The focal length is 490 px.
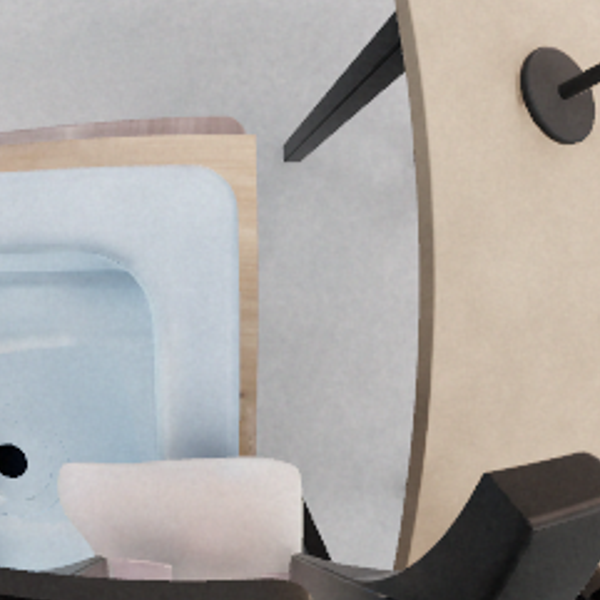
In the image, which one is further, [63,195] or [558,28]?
[558,28]

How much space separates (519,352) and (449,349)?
58 millimetres

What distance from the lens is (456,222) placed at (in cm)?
28.9

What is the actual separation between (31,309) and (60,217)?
0.07 metres

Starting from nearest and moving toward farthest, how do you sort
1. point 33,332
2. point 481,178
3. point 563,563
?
1. point 563,563
2. point 33,332
3. point 481,178

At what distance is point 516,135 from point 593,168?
0.259 feet

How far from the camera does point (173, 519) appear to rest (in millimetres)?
118

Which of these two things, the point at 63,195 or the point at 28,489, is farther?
the point at 28,489

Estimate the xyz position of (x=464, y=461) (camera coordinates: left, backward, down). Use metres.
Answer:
(-0.115, -0.306, 0.107)

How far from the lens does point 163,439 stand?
5.93 inches

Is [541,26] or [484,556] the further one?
[541,26]

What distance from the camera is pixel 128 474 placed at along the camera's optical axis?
120mm

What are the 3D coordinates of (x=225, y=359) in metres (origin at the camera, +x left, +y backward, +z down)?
(0.023, -0.151, 0.019)

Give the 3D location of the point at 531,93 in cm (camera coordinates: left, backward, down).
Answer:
(-16.3, -28.6, -13.4)

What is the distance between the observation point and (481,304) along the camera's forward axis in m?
0.30

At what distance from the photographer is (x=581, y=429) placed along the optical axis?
0.33 m

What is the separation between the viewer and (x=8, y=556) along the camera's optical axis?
0.625 ft

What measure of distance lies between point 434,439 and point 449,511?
0.06m

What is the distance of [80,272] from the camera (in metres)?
0.18

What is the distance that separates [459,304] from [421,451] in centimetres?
9.6

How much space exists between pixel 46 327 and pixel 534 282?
294 mm

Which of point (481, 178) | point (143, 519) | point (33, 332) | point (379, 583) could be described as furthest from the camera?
point (481, 178)

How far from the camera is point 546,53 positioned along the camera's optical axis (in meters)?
0.29
